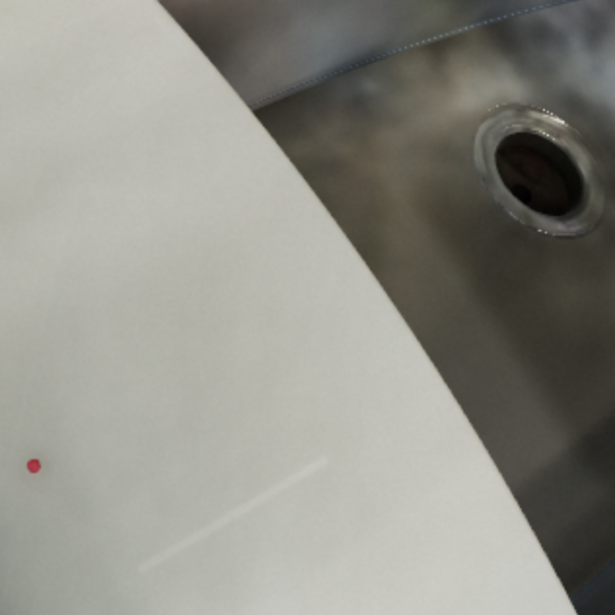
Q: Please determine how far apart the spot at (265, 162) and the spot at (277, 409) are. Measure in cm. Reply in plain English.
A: Around 10.2cm, point to point.
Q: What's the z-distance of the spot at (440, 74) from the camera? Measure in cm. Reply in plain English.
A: 49.2cm.
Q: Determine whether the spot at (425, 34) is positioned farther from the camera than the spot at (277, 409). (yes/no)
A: yes
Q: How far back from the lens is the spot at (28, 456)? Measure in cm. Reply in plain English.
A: It's 20.2cm away.
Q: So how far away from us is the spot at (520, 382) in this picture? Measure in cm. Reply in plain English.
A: 40.9cm, roughly.
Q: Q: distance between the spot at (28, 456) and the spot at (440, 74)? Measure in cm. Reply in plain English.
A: Somewhere around 42.9cm.
